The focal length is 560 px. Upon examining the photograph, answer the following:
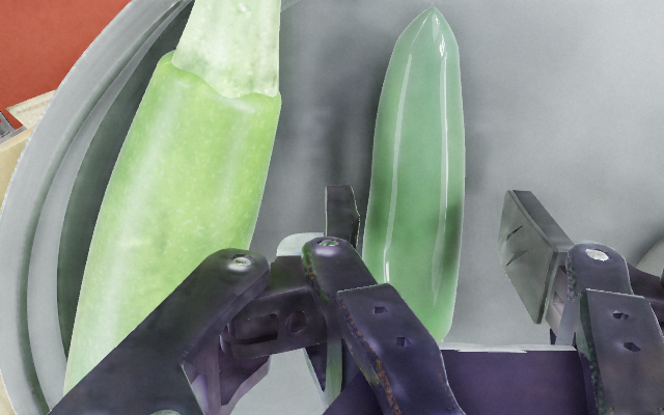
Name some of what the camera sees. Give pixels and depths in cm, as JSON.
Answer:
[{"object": "small green chilli pepper", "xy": [415, 129], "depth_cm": 15.5}]

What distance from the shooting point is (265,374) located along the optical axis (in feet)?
0.406

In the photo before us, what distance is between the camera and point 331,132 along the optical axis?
0.590 feet

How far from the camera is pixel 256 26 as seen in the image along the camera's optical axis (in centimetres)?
13.3

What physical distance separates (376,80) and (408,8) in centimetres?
2.3

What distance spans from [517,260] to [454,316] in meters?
0.068

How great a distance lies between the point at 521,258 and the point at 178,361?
9.4cm

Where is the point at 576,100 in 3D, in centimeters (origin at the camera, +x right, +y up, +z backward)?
(7.6, 3.3, -17.6)

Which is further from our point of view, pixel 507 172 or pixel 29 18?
pixel 29 18

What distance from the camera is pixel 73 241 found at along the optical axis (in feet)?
0.624

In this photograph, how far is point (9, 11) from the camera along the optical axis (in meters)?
0.883

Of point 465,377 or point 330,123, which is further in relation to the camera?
point 330,123

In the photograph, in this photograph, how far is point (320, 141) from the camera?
0.181 metres

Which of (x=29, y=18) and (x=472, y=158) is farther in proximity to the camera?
(x=29, y=18)

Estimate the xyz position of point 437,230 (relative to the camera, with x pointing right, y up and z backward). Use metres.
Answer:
(0.031, -0.007, -0.166)

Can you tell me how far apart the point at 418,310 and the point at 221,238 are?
0.215ft

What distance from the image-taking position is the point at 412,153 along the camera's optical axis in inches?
6.21

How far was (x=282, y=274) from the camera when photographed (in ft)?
0.405
